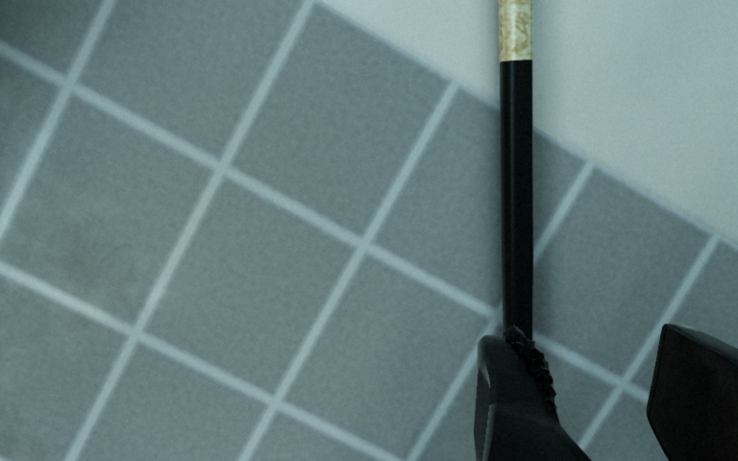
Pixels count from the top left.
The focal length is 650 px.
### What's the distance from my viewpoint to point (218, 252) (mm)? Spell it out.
one hundred sixty-two millimetres

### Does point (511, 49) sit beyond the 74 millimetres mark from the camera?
yes

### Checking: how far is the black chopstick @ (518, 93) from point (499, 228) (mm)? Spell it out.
thirty-four millimetres

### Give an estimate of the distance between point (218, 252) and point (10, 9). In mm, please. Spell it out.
seventy-three millimetres

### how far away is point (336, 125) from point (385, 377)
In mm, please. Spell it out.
sixty-six millimetres

